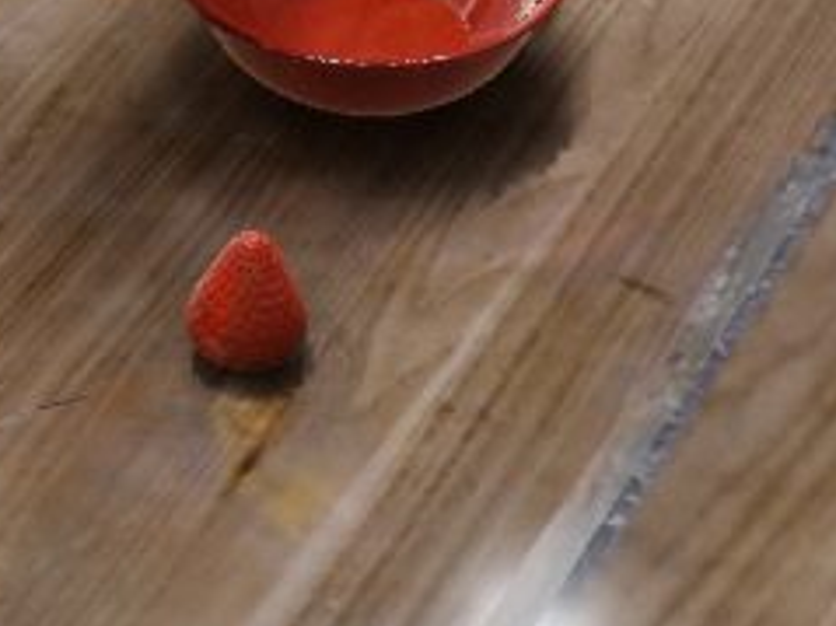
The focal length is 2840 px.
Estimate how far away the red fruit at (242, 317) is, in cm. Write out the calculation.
True span ≈ 4.4 cm
Edges: (204, 356), (290, 271)
Apparent span = √((290 - 204)² + (356 - 271)²) = 121 px
Depth = focal length · true span / apparent span = 2840 · 4.4 / 121 = 103.3 cm
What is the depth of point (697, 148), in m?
1.147
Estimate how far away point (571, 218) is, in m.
1.112
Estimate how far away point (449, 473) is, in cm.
101.0
